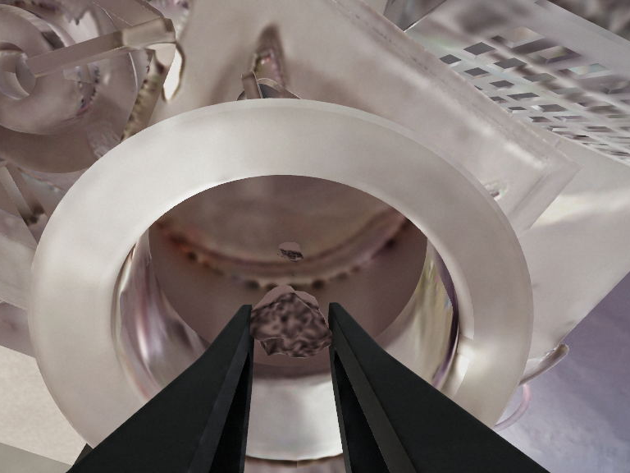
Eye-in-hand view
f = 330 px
Looking at the surface at x=289, y=392 and the gas hose at x=556, y=355, the camera sits closer to the surface at x=289, y=392.
In camera coordinates, the surface at x=563, y=166 has a depth of 251mm.
A string stretched from the gas hose at x=556, y=355 to the surface at x=563, y=166 would measure 336mm.
In the comparison between the surface at x=38, y=176 and the surface at x=377, y=16, the closer to the camera is the surface at x=377, y=16.
The scene depth at the surface at x=31, y=78 is 235mm.
